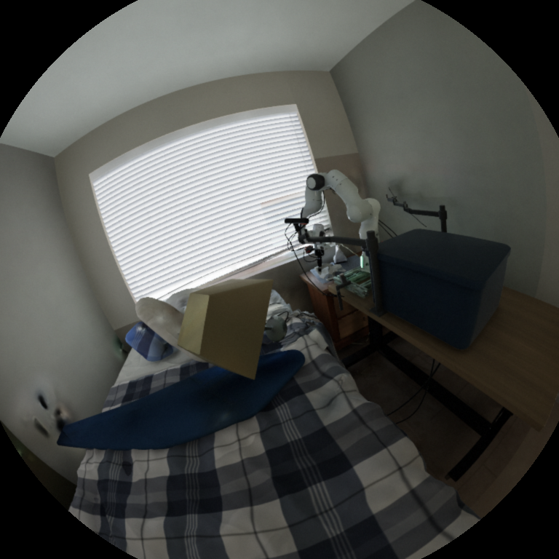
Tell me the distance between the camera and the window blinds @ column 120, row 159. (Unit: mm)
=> 1178
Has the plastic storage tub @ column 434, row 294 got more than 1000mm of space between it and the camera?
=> No
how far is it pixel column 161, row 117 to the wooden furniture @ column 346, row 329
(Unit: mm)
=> 2237
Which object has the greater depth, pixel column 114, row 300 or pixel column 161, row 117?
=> pixel column 114, row 300
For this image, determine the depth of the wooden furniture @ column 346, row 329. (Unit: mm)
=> 1599
